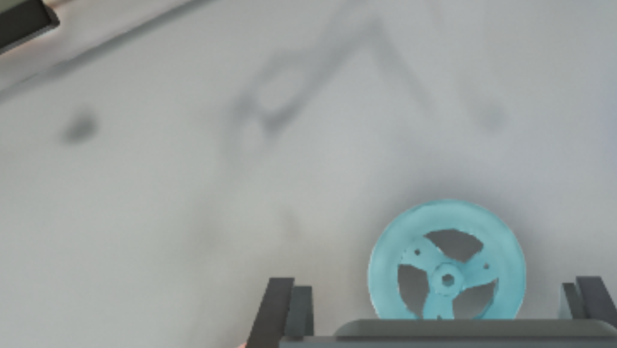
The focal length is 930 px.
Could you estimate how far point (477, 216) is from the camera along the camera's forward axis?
175 mm

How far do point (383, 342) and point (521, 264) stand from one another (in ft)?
0.409

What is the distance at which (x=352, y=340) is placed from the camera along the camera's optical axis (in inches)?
2.26

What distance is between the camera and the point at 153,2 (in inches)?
7.09

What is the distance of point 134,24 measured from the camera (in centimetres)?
18.1

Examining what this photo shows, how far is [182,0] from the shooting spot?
180 millimetres

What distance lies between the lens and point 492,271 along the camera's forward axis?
0.177 metres

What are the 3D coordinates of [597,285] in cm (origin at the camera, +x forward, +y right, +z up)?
(14.9, 4.7, -1.8)

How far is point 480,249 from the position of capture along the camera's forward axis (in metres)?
0.178

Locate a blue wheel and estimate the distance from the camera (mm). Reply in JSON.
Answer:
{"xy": [470, 222], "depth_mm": 176}

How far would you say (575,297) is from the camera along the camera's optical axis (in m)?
0.145

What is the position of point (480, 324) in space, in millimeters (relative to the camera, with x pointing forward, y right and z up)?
(71, 13, -12)
